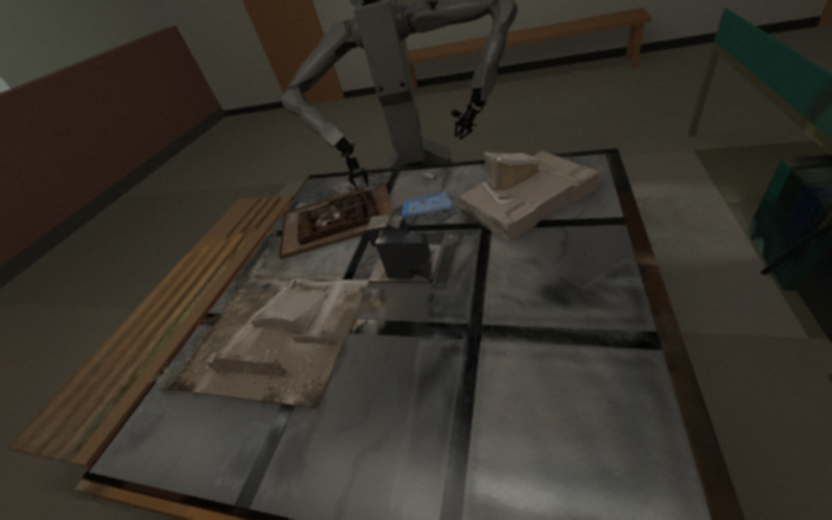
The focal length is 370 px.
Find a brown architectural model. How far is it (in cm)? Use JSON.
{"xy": [359, 213], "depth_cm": 198.4}
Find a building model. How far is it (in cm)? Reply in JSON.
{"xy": [391, 237], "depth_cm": 149.1}
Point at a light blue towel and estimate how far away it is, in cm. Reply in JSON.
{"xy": [442, 200], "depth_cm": 193.1}
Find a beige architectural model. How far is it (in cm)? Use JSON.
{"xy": [527, 198], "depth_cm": 169.3}
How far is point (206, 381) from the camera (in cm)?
142.3
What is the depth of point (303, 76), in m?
1.99
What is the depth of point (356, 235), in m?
1.91
